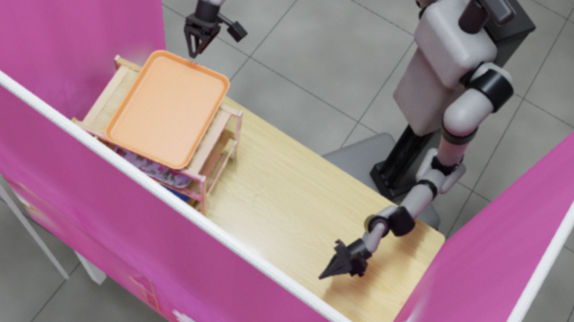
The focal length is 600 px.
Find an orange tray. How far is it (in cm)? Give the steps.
Location: (161, 111)
Endpoints: (130, 88), (206, 129)
Size in the image = √((206 - 130)² + (129 - 88)²) = 86 px
True size ≈ 22.3 cm
Depth = focal length × true size / size in the image = 600 × 22.3 / 86 = 155.6 cm
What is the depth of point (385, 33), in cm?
300.0
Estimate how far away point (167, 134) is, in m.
1.500
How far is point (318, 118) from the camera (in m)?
2.775
